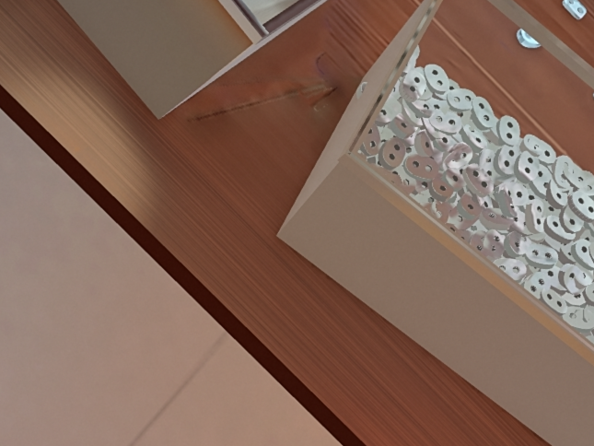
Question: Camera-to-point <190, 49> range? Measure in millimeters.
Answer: 1122 mm

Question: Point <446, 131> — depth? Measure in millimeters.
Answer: 1250 mm

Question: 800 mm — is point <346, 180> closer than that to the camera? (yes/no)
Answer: no

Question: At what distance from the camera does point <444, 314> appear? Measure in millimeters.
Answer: 1179 mm

